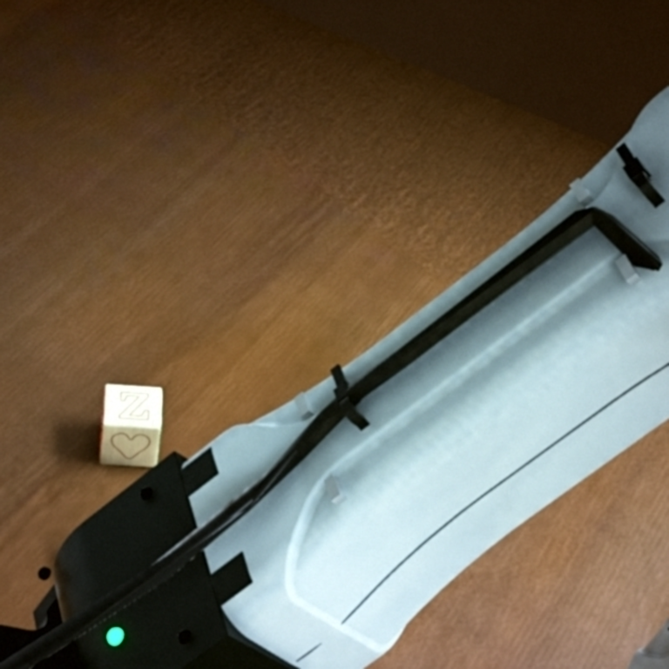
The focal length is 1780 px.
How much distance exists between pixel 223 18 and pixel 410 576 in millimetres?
843

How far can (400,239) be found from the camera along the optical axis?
1.10 m

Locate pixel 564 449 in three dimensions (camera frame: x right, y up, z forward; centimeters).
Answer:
(5.9, -3.0, 45.4)

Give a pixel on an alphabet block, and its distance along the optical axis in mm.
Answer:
(141, 435), 907 mm

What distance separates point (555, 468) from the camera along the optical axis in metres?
0.46

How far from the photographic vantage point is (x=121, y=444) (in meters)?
0.91

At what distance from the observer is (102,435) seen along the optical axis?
35.68 inches

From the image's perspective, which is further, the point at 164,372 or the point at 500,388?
the point at 164,372

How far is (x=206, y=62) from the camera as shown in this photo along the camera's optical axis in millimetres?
1211

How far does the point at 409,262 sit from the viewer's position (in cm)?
108.2

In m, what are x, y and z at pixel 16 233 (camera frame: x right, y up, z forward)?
(-0.188, 0.060, 1.048)

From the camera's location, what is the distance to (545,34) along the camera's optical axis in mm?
1184

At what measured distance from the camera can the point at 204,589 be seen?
463mm

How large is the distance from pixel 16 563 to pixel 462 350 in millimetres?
469

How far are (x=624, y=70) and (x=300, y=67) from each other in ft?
0.72

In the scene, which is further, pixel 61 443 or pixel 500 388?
pixel 61 443

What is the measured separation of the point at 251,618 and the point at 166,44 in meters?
0.82
